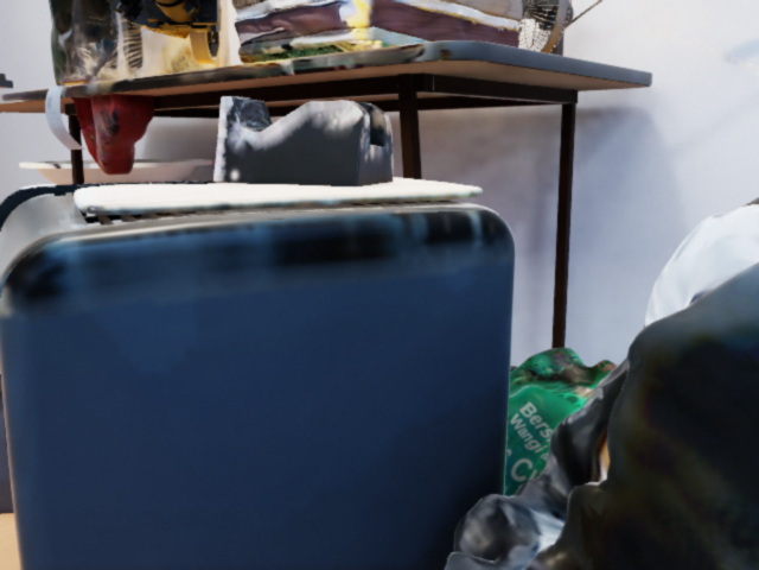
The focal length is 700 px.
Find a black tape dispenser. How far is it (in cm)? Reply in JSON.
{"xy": [248, 145], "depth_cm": 65.0}
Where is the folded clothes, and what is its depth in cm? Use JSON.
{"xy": [364, 33], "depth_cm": 83.9}
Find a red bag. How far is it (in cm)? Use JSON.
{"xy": [126, 121], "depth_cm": 121.3}
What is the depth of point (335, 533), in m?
0.534
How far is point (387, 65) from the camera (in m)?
0.784
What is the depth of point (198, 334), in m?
0.455
